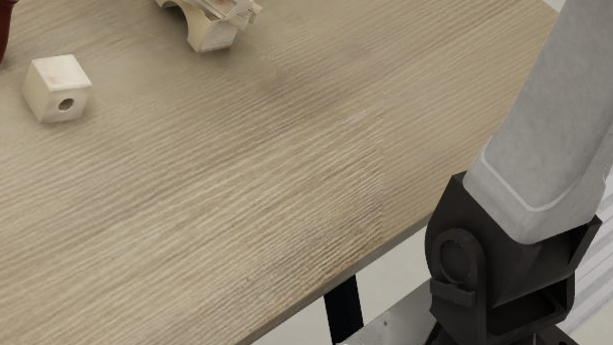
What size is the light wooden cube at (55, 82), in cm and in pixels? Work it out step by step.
Real span ≈ 4.1 cm
Edge pixels: (52, 57), (61, 121)
Span in the image = sqrt((61 - 52)^2 + (121 - 57)^2) = 65 px
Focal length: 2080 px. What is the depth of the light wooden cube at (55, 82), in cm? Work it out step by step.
Depth = focal length * real span / span in the image = 2080 * 4.1 / 65 = 131.2 cm
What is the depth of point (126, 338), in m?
1.19
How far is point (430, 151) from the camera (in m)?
1.42
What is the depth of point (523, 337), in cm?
117.9
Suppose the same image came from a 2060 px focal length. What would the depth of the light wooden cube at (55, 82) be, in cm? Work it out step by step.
Depth = focal length * real span / span in the image = 2060 * 4.1 / 65 = 129.9 cm
